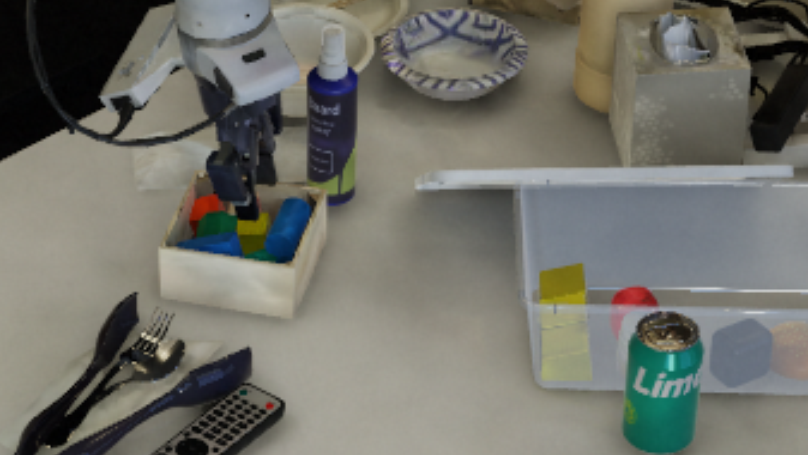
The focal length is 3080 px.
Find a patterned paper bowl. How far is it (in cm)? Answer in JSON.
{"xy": [475, 41], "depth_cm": 321.9}
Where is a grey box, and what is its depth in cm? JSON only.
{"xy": [677, 123], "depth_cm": 298.8}
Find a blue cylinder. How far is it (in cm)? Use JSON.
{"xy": [276, 240], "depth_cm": 289.5}
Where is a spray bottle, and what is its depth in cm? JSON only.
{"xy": [341, 118], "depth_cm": 295.4}
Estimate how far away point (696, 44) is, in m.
3.064
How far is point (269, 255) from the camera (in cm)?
290.8
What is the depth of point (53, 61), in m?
4.442
